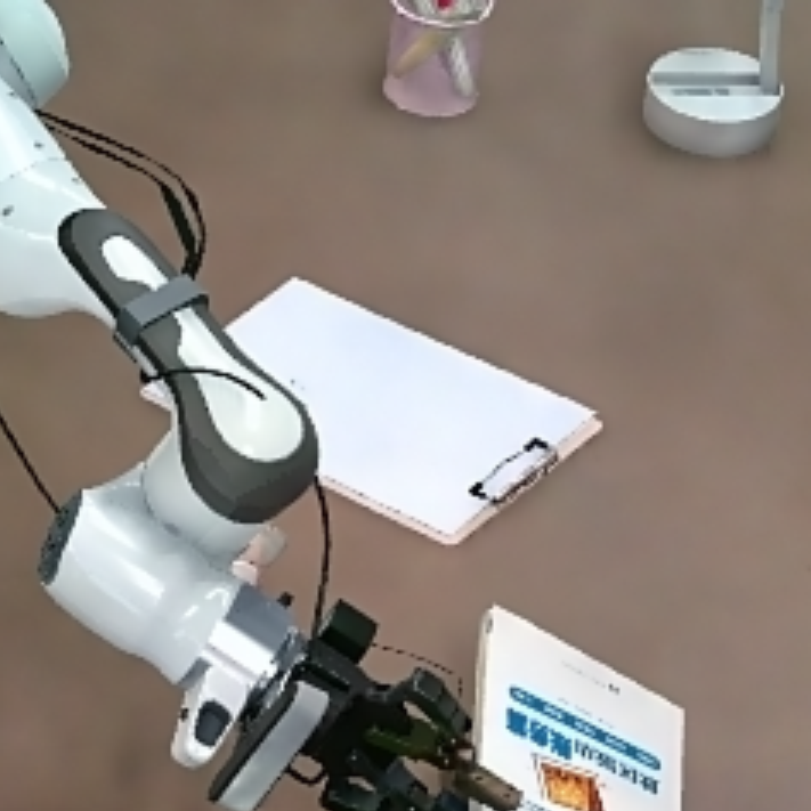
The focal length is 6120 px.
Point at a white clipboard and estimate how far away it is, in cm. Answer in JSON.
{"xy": [422, 415], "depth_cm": 488.6}
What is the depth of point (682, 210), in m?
5.17
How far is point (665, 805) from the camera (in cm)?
445.0
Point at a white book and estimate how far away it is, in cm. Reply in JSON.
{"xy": [535, 720], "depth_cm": 443.4}
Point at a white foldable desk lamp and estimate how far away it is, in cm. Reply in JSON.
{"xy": [689, 83], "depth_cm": 527.8}
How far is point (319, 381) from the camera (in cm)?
491.0
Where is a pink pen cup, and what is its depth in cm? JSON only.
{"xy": [439, 87], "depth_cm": 522.7}
